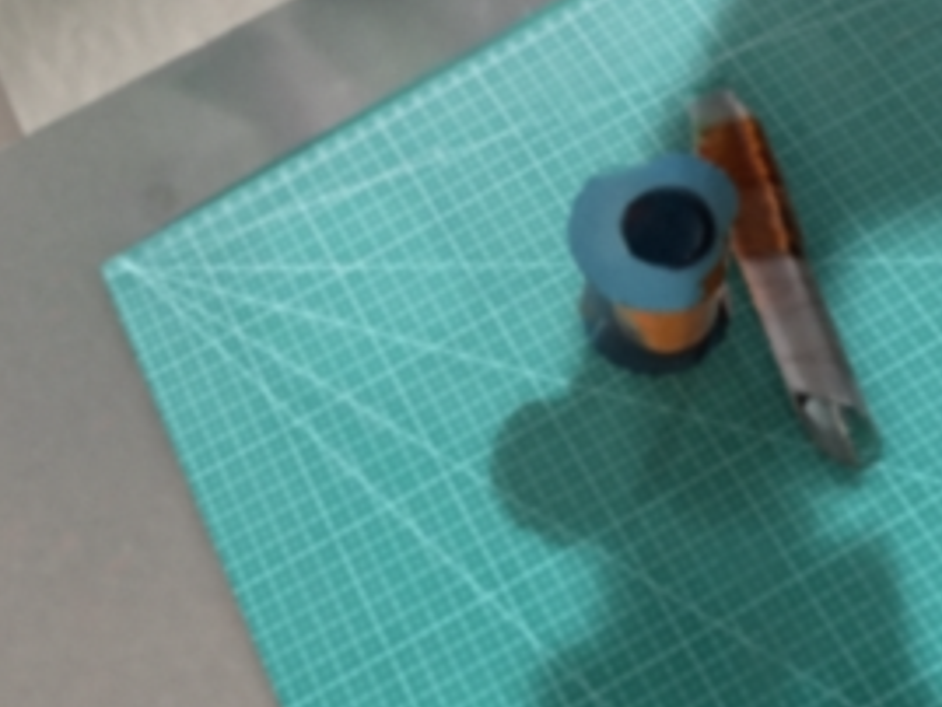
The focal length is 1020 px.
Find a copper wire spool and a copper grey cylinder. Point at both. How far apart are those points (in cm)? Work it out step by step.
Copper wire spool: pixel (663, 208), depth ≈ 36.1 cm
Copper grey cylinder: pixel (810, 383), depth ≈ 37.4 cm
Gap in the image plane ≈ 8.4 cm
Depth gap = 37.4 - 36.1 = 1.3 cm
Distance = √(gap in the image plane² + depth gap²) = √(8.4² + 1.3²) = 8.5 cm
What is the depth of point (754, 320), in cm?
40.9
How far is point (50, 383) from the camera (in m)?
0.436
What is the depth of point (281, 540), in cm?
40.1
